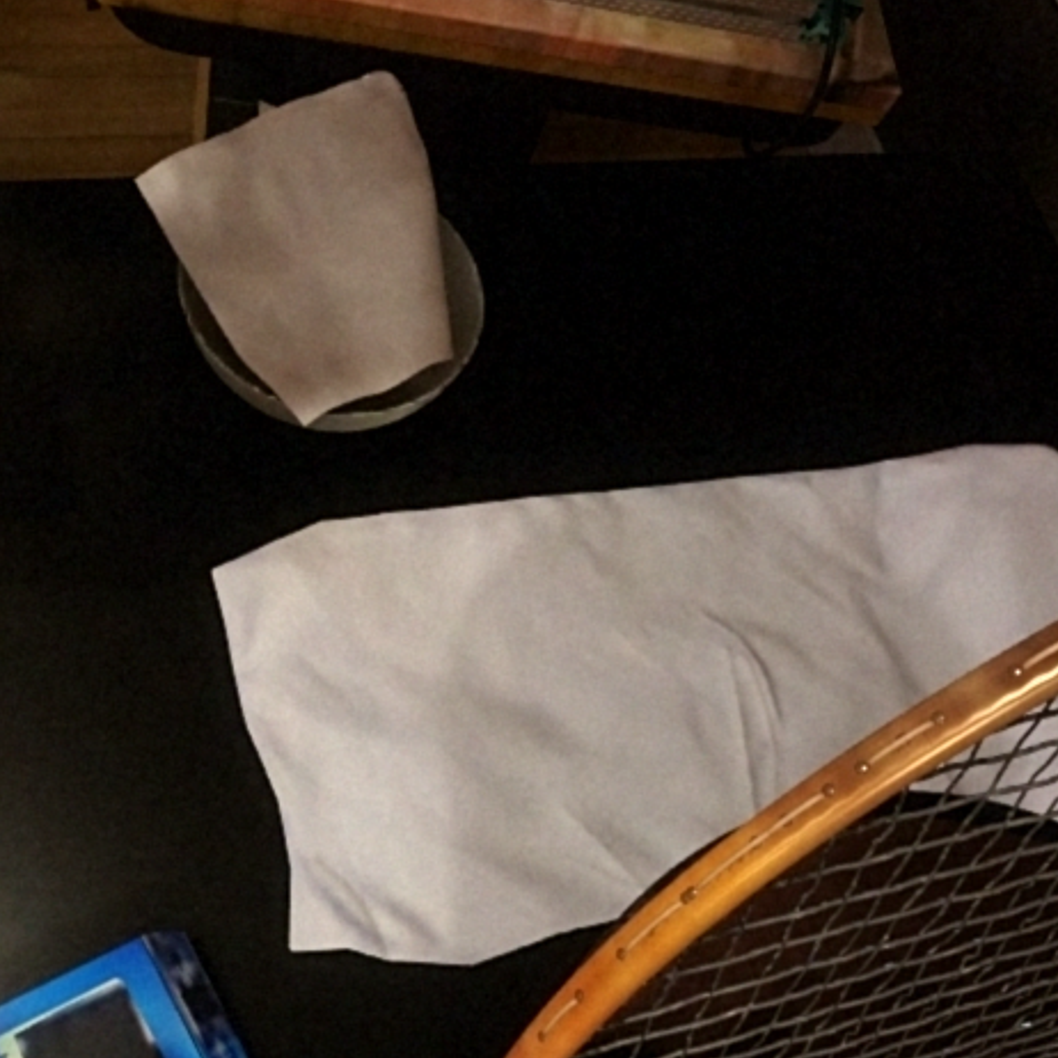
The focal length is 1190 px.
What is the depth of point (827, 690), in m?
0.67
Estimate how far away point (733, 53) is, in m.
0.88
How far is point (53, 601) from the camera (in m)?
0.60
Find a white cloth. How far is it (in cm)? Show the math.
Position in the image: (310, 271)
Endpoints: (258, 113), (391, 388)
Size in pixels = √((391 − 258)² + (388 − 113)²) = 305 px
Real size ≈ 16.5 cm
Distance = focal length × real size / size in pixels = 1190 × 16.5 / 305 = 64.4 cm
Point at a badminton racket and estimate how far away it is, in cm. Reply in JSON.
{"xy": [823, 804], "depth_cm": 14.6}
